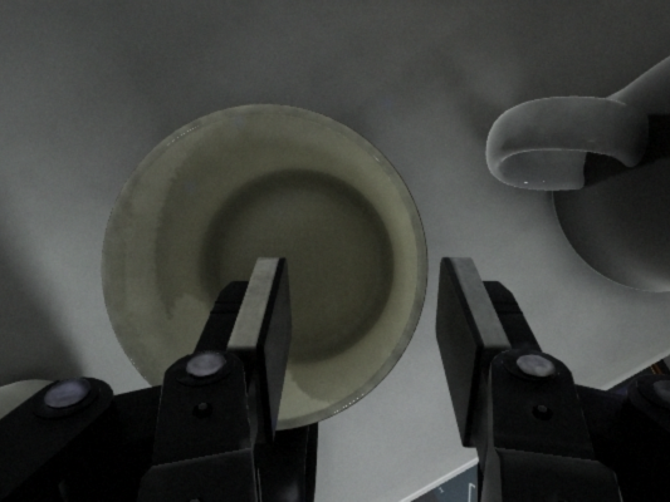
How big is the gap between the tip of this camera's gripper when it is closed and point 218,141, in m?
0.073

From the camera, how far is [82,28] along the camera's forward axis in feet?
0.823

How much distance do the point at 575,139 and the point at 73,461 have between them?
141 mm

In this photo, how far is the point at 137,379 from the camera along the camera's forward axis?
0.804ft

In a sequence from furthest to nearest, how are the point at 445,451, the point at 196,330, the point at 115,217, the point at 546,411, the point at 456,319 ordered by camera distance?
1. the point at 445,451
2. the point at 196,330
3. the point at 115,217
4. the point at 456,319
5. the point at 546,411

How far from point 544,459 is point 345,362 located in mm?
140

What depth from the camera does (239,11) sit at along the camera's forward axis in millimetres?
247

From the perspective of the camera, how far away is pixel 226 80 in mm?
246

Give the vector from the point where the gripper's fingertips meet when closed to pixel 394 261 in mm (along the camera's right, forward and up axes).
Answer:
(17, 91, 5)

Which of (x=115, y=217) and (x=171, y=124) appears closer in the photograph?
(x=115, y=217)

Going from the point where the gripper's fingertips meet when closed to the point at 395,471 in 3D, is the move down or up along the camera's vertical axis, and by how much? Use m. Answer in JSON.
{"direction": "down", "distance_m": 0.086}

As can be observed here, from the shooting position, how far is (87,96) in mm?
250

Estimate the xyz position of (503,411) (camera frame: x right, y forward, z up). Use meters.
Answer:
(0.023, 0.074, -0.022)

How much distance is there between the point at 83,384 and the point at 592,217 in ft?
0.599

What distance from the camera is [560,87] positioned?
0.238 metres

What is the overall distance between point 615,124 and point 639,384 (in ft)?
0.316

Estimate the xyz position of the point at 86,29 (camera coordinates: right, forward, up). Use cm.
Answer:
(-11.2, 25.1, 10.0)

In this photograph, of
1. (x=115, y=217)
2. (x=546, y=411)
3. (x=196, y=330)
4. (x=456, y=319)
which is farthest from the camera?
(x=196, y=330)

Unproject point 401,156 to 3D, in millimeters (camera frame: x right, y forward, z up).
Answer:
(29, 241, 42)

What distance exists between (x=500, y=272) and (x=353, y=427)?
9.3 centimetres

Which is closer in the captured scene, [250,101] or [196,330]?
[196,330]

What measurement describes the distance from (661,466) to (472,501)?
38.3cm

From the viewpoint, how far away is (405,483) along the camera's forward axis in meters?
0.237

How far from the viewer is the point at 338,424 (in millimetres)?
239

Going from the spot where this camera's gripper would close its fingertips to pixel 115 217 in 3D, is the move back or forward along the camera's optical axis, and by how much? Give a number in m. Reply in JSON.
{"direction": "forward", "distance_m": 0.025}

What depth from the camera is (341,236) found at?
22.8 cm

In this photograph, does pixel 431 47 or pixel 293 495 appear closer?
pixel 293 495
